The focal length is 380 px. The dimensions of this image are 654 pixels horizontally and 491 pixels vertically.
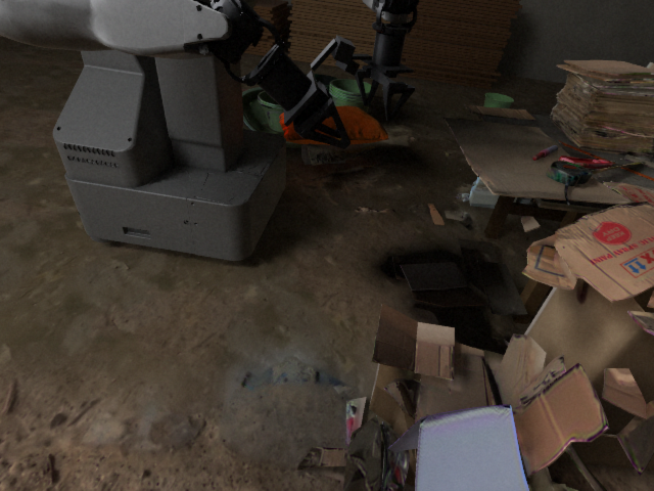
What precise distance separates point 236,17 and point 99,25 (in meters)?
0.174

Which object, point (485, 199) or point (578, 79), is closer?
point (578, 79)

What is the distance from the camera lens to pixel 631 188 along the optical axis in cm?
81.1

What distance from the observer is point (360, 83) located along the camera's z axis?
2.671ft

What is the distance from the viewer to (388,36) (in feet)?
2.316

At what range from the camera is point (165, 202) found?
3.318ft

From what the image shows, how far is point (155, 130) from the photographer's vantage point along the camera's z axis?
1.039 m

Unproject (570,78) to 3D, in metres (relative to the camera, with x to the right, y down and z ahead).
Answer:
(0.720, -0.492, 1.080)

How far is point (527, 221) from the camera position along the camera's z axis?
2.667ft

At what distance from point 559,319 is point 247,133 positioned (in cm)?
111.7

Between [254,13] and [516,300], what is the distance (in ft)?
3.117

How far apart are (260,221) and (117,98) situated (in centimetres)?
48.2

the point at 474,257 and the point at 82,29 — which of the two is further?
the point at 474,257

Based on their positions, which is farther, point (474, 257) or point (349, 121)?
point (349, 121)

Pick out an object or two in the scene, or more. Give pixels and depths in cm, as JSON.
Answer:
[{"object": "cardboard sheet", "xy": [511, 153], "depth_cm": 90.9}, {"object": "tape measure", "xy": [571, 173], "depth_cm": 77.8}, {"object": "dark grey panel", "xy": [452, 277], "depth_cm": 117.1}]

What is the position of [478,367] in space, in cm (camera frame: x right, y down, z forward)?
(32.2, 25.8, 78.4)

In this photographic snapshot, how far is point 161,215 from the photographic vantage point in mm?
1040

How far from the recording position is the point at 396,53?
727 mm
